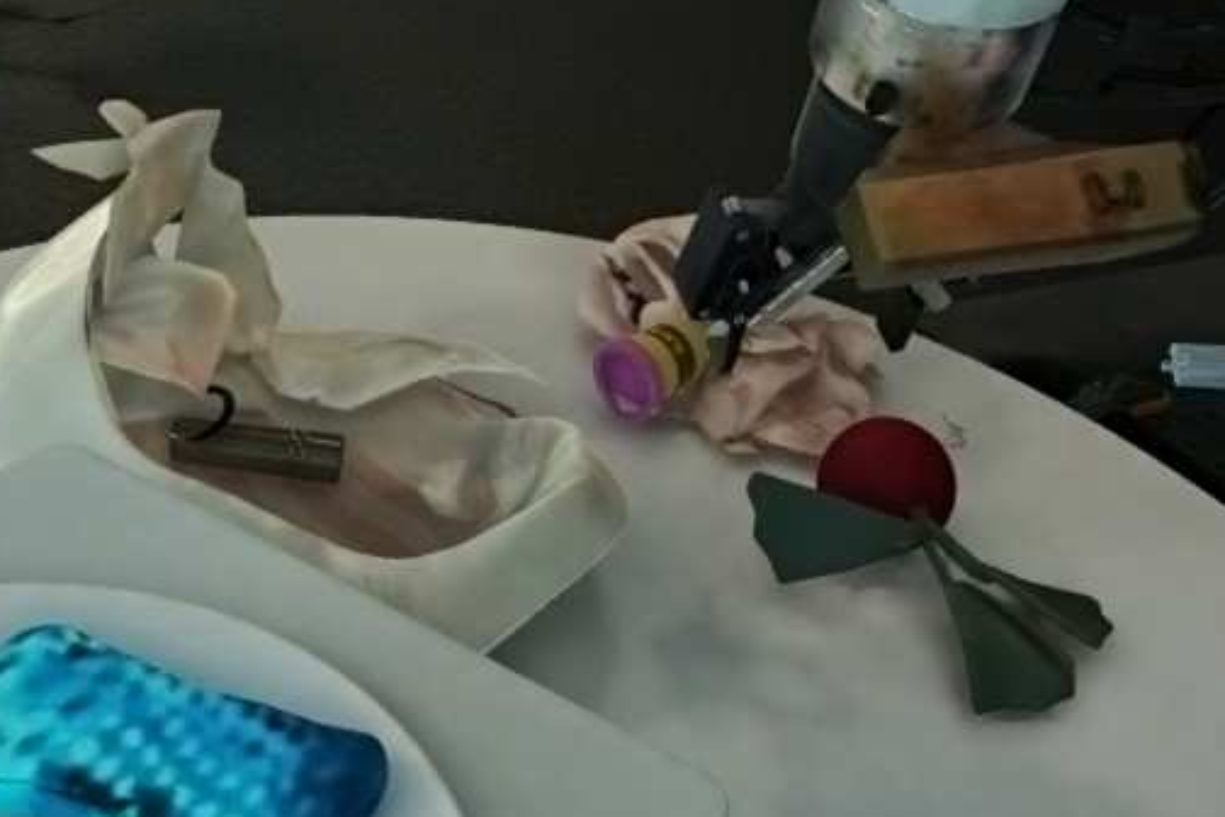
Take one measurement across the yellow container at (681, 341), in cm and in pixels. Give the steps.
Actual size: about 3.9 cm
Edge pixels: (659, 323), (689, 381)
Apparent size = sqrt((689 - 659)^2 + (381 - 323)^2) = 65 px
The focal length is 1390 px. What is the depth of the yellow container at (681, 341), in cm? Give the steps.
Distance from the camera = focal length * actual size / apparent size = 1390 * 3.9 / 65 = 83.4 cm
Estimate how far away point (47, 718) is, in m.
0.35
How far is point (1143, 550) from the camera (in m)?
0.81
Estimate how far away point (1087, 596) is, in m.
0.75
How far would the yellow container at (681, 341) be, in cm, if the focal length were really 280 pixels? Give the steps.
Distance from the camera = focal length * actual size / apparent size = 280 * 3.9 / 65 = 16.8 cm
